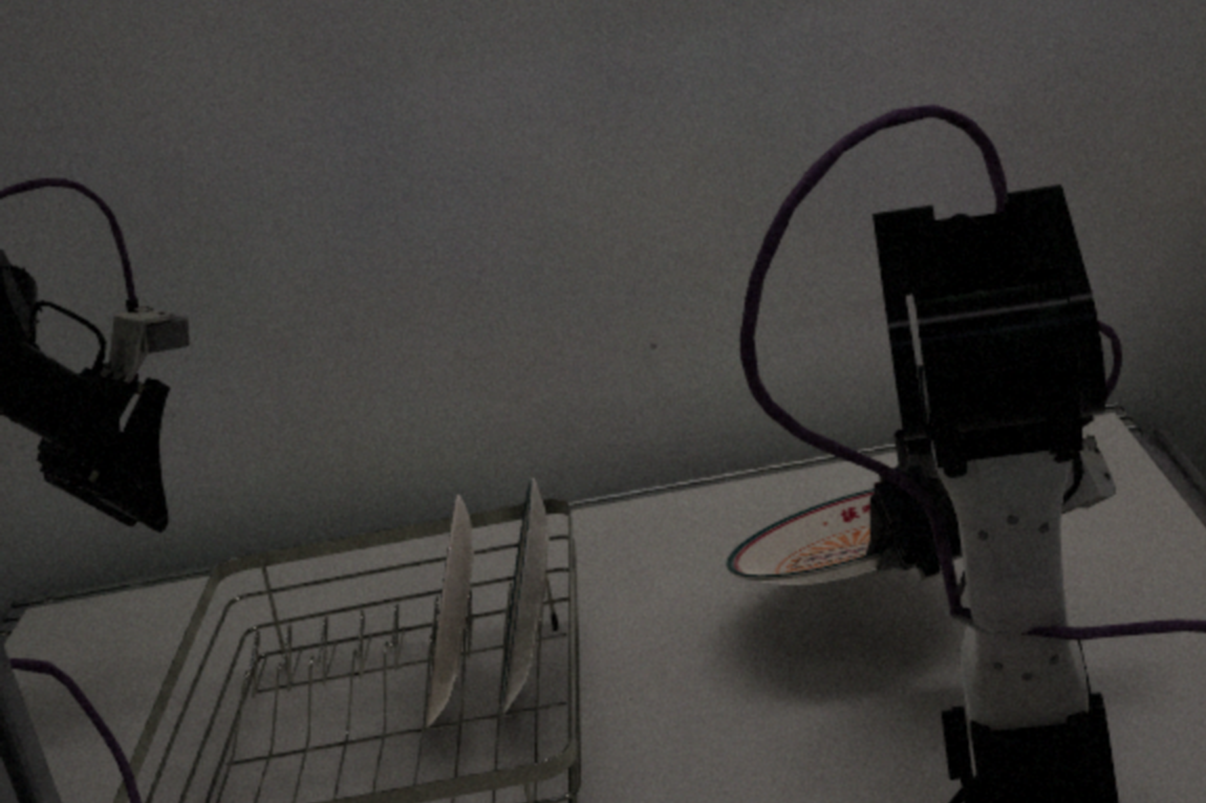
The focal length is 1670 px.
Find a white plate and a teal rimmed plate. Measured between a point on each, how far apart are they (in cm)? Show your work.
White plate: at (527, 623), depth ~ 122.0 cm
Teal rimmed plate: at (808, 548), depth ~ 137.1 cm
Gap in the image plane ~ 22.2 cm
Depth gap = 137.1 - 122.0 = 15.1 cm
Straight-line distance = sqrt(gap in the image plane**2 + depth gap**2) = sqrt(22.2**2 + 15.1**2) = 26.8 cm
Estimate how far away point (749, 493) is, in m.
1.63
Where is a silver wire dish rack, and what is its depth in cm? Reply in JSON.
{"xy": [493, 780], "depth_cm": 104.6}
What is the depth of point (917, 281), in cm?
76.2
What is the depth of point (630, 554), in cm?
154.9
